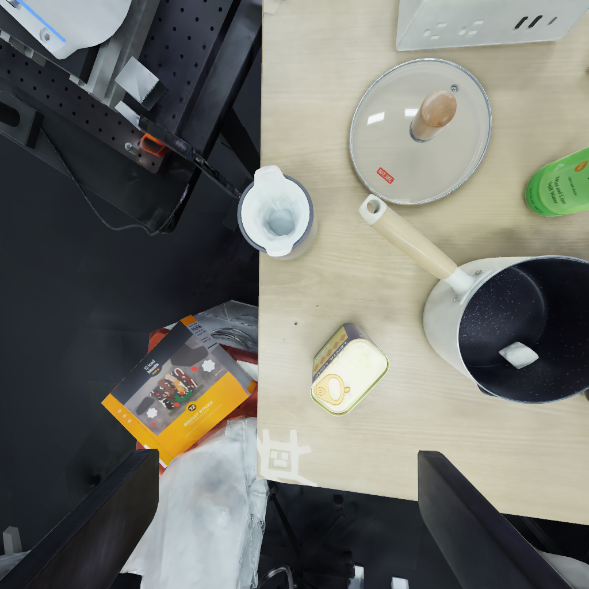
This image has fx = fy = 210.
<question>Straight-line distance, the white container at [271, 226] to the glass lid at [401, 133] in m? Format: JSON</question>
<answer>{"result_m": 0.195}</answer>
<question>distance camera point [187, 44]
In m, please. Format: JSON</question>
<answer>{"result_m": 0.300}</answer>
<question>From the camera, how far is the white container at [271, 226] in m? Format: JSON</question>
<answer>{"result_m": 0.284}</answer>
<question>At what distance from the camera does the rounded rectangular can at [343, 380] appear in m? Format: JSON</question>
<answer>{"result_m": 0.248}</answer>
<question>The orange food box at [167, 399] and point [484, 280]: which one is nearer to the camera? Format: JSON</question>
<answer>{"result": "point [484, 280]"}</answer>
